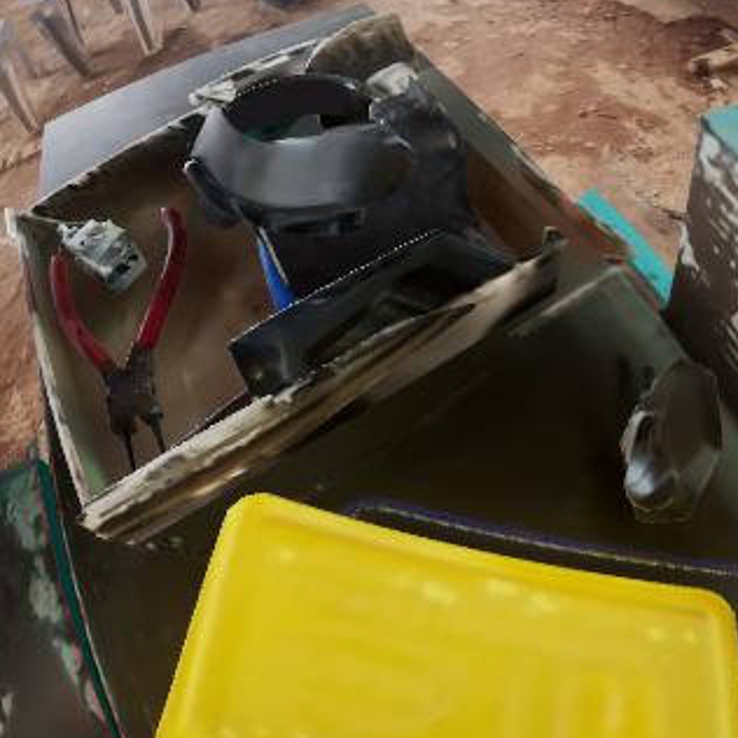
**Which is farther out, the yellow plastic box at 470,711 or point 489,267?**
point 489,267

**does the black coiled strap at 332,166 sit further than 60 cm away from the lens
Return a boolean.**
False

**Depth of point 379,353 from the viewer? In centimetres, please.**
23.8

